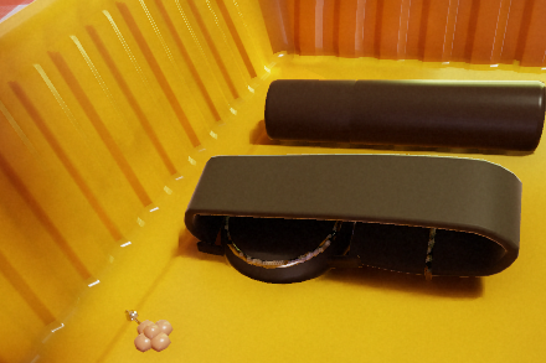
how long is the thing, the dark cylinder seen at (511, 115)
73 millimetres
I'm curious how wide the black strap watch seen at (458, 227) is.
25 millimetres
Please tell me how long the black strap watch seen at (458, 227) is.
73 millimetres
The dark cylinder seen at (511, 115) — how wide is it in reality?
18 millimetres
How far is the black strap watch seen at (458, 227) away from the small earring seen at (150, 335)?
67 millimetres
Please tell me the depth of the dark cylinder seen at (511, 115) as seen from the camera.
147 millimetres
